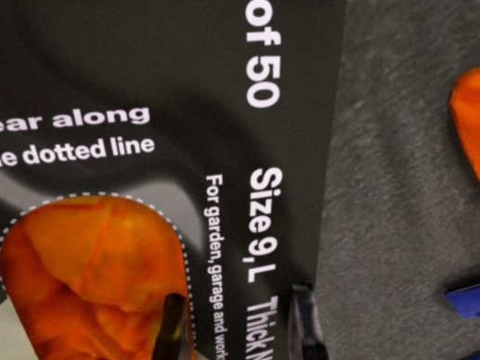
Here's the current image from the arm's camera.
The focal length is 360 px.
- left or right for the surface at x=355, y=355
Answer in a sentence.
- To reach the surface at x=355, y=355, the hand has to go right.
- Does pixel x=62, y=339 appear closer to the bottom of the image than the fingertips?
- Yep.
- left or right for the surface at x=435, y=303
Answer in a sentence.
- To reach the surface at x=435, y=303, the hand has to go right.
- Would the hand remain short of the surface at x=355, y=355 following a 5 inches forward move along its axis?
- Nope
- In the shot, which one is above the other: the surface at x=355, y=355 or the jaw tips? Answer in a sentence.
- In the shot, the jaw tips are above the surface at x=355, y=355.
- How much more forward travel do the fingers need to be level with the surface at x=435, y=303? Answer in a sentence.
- Along the tool axis, the surface at x=435, y=303 sits beyond the tool tip by 7.5 centimeters.
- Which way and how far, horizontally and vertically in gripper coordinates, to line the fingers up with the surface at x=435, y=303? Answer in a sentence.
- The alignment correction needed for the surface at x=435, y=303 in the gripper's frame is 12.3 centimeters right and 9.8 centimeters down.
